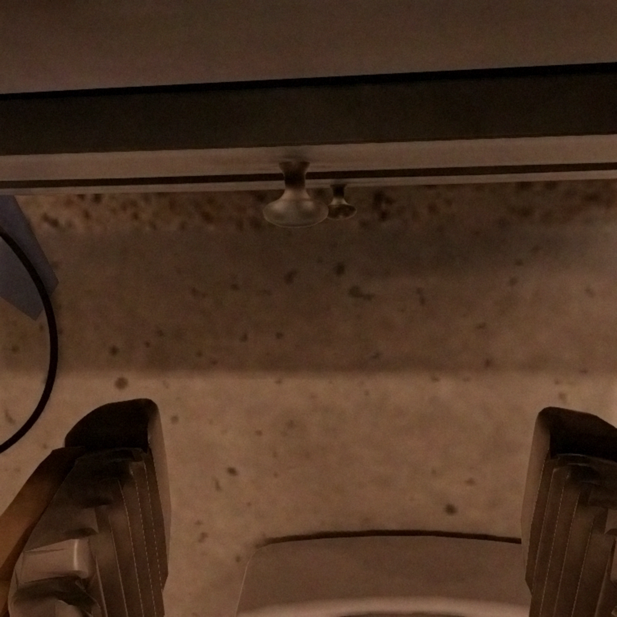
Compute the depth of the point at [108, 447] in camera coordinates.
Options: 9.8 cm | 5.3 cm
9.8 cm

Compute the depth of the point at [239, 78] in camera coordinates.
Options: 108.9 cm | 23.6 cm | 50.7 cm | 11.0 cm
11.0 cm

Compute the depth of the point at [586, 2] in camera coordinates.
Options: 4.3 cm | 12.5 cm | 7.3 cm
7.3 cm

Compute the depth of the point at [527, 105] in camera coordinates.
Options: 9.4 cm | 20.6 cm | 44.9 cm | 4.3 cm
20.6 cm

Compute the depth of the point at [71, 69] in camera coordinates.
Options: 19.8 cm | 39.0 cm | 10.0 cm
10.0 cm

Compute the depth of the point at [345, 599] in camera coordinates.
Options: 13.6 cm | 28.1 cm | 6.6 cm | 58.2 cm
58.2 cm

